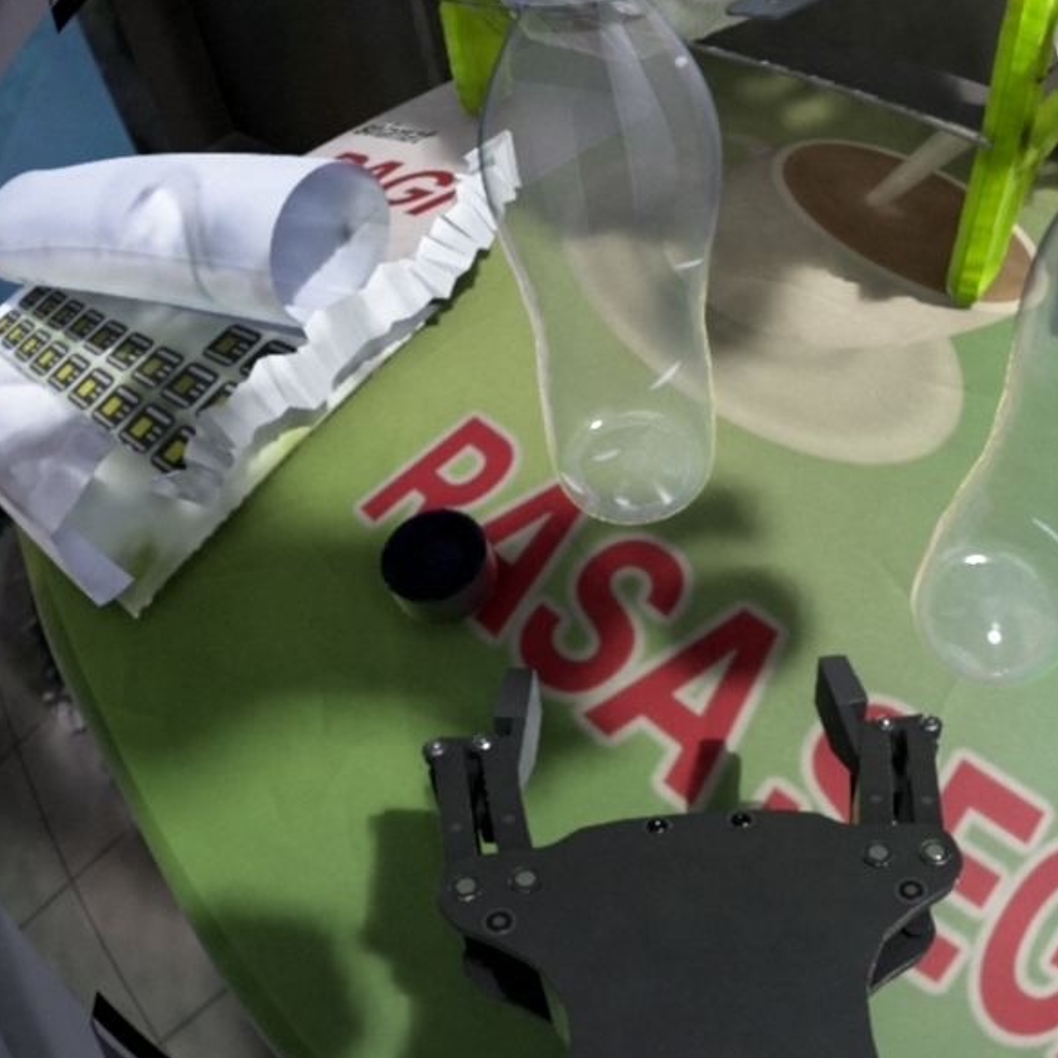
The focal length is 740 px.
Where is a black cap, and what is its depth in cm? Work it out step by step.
Location: (414, 565)
Edges: (390, 591), (488, 542)
Apparent size = sqrt((488 - 390)^2 + (591 - 542)^2) = 110 px
True size ≈ 3.9 cm
Depth = focal length * true size / apparent size = 740 * 3.9 / 110 = 26.2 cm
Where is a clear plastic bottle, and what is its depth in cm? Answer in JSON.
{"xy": [605, 88], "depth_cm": 15.3}
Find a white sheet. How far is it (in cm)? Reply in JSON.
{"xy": [195, 398], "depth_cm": 34.6}
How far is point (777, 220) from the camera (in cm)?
40.5
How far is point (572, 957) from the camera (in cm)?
9.5
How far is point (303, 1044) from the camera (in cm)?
16.3
